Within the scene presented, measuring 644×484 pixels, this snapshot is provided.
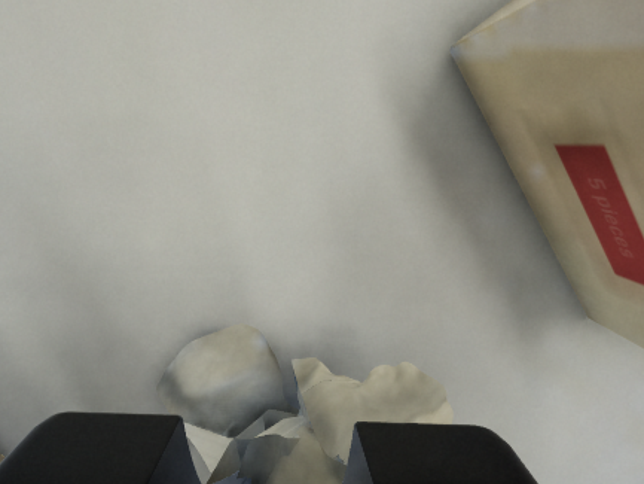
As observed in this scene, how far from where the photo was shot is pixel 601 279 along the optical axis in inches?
5.06

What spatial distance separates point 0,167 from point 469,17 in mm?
171

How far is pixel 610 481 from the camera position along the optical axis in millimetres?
193

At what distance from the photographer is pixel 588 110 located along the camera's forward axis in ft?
0.283

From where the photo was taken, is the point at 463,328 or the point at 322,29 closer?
the point at 322,29

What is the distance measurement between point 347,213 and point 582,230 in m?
0.078

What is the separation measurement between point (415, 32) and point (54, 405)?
21.3cm

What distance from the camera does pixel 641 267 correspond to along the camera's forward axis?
0.353 feet

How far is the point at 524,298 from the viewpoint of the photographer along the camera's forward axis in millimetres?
149

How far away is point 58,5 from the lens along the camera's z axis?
9.0cm

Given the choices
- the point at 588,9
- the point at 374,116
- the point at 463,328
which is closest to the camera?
the point at 588,9

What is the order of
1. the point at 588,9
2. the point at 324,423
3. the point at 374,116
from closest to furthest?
the point at 588,9
the point at 324,423
the point at 374,116

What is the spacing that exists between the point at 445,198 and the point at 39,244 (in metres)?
0.159

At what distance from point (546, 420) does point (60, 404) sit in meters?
0.233

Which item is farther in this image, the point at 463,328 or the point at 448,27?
the point at 463,328

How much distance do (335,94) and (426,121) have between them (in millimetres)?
34

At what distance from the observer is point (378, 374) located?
110 mm

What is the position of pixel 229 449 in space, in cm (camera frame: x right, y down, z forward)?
(-3.6, 7.7, 11.5)

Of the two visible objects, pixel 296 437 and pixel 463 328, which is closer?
pixel 296 437

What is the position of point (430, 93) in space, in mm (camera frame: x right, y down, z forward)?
(36, -53, 117)

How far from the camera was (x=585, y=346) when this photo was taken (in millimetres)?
162

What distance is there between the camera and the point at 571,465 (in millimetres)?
186

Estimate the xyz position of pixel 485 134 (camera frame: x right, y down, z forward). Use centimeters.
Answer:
(5.8, -3.9, 12.5)
